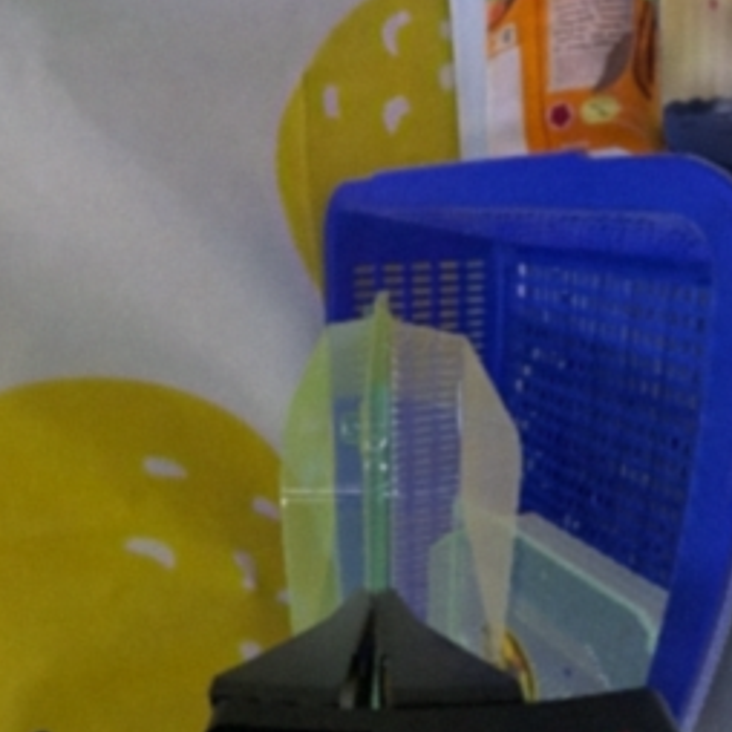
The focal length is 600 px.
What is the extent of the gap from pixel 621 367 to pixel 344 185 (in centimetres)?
17.1

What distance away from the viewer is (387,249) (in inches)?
13.36

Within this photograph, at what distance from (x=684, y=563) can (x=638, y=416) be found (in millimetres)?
141

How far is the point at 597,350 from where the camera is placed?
0.292 meters

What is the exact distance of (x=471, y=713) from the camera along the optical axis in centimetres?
7.7

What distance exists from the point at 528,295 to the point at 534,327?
0.024 m

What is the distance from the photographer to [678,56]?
0.180 metres

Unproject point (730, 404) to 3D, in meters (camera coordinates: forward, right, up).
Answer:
(0.125, 0.087, -0.011)

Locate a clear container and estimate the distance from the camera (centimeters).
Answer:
[439, 520], 16.0 centimeters

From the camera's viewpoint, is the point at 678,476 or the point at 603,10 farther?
the point at 678,476

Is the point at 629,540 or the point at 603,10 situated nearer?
the point at 603,10

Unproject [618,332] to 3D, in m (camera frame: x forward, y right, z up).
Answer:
(0.278, 0.124, 0.015)

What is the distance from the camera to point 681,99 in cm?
18.4

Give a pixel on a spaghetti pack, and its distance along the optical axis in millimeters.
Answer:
(719, 90), 169 millimeters

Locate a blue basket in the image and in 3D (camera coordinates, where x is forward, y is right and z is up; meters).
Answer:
(719, 226), at (0.121, 0.083, 0.031)

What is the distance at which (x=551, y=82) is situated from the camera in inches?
9.59

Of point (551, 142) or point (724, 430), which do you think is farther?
point (551, 142)

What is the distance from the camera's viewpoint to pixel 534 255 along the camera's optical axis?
33.3 cm

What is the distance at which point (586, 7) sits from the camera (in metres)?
0.219

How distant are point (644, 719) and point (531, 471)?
11.47 inches
